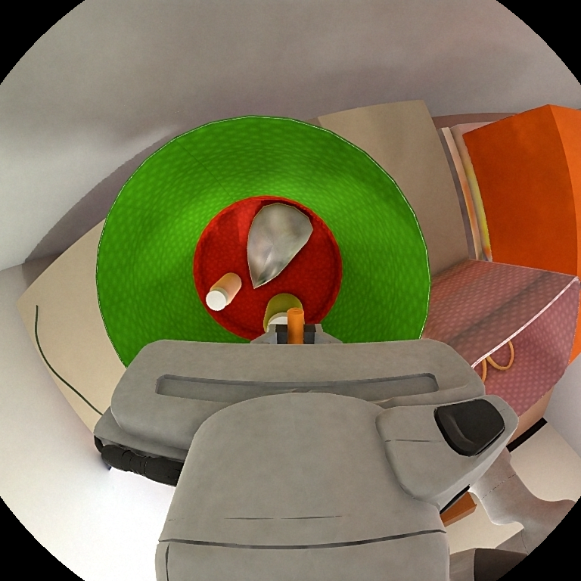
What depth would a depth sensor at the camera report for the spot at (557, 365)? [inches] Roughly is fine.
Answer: 8 inches
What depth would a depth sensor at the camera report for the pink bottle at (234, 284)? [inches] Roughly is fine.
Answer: 14 inches
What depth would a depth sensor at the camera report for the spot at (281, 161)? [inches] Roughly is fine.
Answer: 10 inches
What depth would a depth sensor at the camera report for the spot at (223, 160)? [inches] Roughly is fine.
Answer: 9 inches
